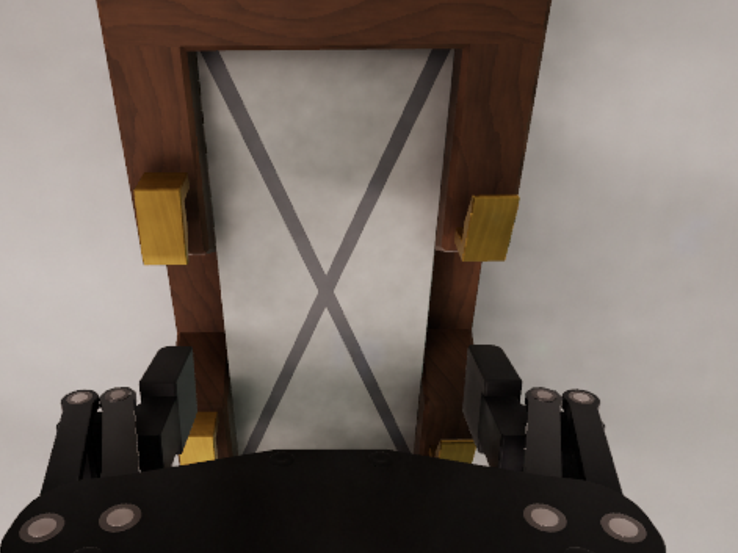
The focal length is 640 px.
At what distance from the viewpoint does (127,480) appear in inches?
3.76

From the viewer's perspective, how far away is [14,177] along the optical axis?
0.22 metres

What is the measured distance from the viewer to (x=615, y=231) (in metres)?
0.25

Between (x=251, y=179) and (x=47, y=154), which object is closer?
(x=251, y=179)

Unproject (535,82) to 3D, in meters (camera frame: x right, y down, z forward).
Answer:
(0.035, -0.041, 0.138)

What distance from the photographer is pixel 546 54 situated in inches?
8.36

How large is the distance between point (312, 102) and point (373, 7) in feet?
0.08

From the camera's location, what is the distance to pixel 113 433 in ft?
0.37

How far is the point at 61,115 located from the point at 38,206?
0.04 meters

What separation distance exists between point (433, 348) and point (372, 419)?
0.03m

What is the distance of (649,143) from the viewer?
0.23 metres

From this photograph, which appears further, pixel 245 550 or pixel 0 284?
pixel 0 284

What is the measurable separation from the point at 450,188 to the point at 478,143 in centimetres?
1.2

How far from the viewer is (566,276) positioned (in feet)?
0.85

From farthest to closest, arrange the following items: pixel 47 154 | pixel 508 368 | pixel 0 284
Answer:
pixel 0 284 → pixel 47 154 → pixel 508 368

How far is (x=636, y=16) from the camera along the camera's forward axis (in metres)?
0.21

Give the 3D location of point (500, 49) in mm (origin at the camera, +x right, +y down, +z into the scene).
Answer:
(27, -46, 133)

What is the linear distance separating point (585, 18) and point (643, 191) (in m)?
0.07

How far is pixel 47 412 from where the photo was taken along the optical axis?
0.910 ft

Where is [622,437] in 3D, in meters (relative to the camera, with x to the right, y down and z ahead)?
(0.119, 0.076, 0.310)

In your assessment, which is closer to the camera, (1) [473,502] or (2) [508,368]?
(1) [473,502]

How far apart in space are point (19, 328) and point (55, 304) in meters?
0.02

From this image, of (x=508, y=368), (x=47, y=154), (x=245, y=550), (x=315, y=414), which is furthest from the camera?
(x=47, y=154)
